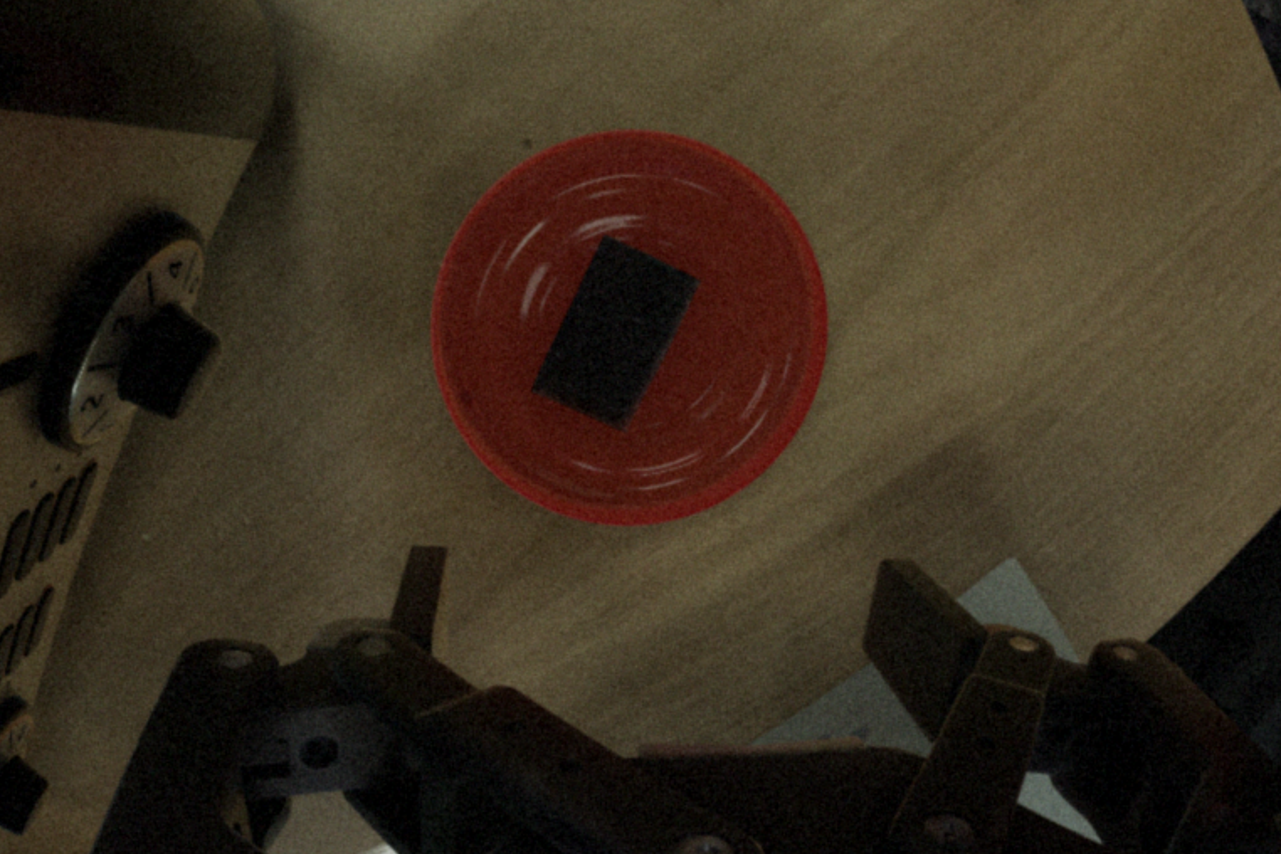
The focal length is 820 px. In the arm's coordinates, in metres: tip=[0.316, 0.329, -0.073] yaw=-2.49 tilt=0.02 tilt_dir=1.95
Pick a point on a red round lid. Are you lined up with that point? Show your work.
Red round lid: at (607, 291)
Going straight down, the gripper lands at: (643, 525)
Error right in the picture ≈ -0.013 m
Error up in the picture ≈ 0.054 m
Picture right, in the arm's axes = (cos(yaw), sin(yaw)) = (cos(-2.49), sin(-2.49)) = (-0.795, -0.606)
Picture up, in the arm's axes = (-sin(yaw), cos(yaw)) = (0.606, -0.795)
Move = error right × picture right + error up × picture up = -0.013 × (-0.795, -0.606) + 0.054 × (0.606, -0.795) = (0.043, -0.035) m
Goal = tip + move = (0.316, 0.329) + (0.043, -0.035) = (0.359, 0.294) m
Length of the move = √(0.043² + (-0.035)²) = 0.055 m
Lined up (within 0.02 m)? 0.055 ≥ 0.02, so no
